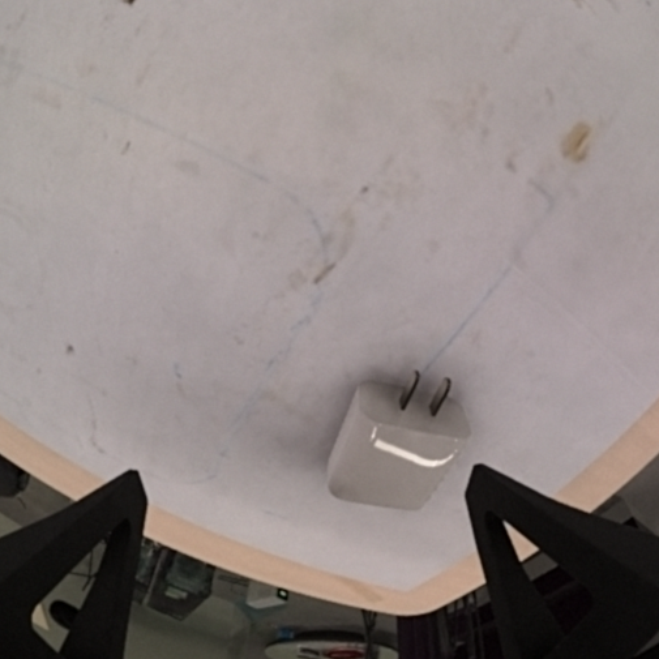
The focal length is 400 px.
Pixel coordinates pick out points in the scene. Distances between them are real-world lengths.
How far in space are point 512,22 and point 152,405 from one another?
215 millimetres

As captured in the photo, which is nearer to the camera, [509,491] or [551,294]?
[509,491]

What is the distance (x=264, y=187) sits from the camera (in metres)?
0.126

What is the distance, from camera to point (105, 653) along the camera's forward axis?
2.48 inches

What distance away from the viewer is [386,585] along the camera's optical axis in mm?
254

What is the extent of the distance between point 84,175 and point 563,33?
7.08 inches

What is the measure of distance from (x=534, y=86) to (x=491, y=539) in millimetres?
142

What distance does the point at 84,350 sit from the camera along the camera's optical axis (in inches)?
6.36

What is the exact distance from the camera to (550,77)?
10.1 cm

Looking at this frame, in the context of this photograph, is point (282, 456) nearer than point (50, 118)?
No

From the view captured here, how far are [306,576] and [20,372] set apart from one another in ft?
0.854

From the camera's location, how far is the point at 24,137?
11.4 centimetres

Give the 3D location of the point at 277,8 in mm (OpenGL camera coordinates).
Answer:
(-16, 101, -96)

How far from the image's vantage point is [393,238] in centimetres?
13.3

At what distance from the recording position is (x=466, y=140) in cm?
11.5

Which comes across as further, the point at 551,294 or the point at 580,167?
the point at 551,294

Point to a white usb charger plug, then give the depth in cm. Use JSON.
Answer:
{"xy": [366, 465], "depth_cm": 14.7}

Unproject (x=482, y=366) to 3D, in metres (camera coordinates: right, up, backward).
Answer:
(0.063, -0.015, -0.156)
